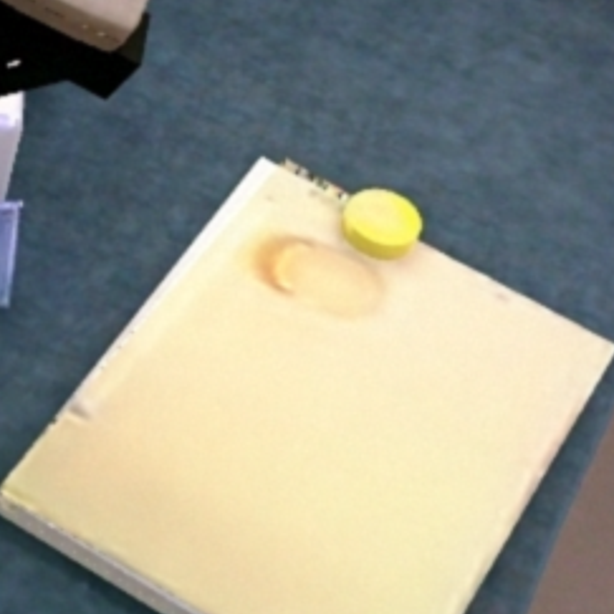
### narrower than 0.9 inches, the yellow round lid at column 397, row 221?
no

